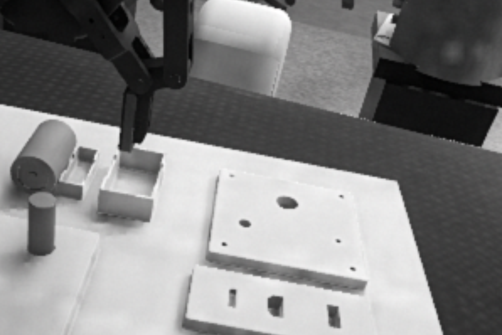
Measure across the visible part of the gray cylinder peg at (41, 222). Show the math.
Actual size ≈ 4.0 cm
Edge pixels: (41, 192), (41, 255)
Size in pixels = 255 − 192 = 63 px
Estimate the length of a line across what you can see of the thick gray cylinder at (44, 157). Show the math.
Actual size ≈ 3.1 cm
Edge pixels: (25, 146), (63, 169)
Size in pixels = √((63 − 25)² + (169 − 146)²) = 44 px
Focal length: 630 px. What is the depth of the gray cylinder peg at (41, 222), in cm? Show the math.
Distance from the camera = focal length × actual size ÷ size in pixels = 630 × 4.0 ÷ 63 = 40.0 cm
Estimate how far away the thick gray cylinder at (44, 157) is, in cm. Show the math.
Distance from the camera = focal length × actual size ÷ size in pixels = 630 × 3.1 ÷ 44 = 44.4 cm
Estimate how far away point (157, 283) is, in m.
0.403
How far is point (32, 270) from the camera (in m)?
0.375
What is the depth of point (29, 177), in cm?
44.8
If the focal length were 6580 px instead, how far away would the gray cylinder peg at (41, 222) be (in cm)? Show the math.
Distance from the camera = focal length × actual size ÷ size in pixels = 6580 × 4.0 ÷ 63 = 417.8 cm
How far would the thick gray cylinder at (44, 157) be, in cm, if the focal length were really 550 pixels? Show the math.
Distance from the camera = focal length × actual size ÷ size in pixels = 550 × 3.1 ÷ 44 = 38.8 cm
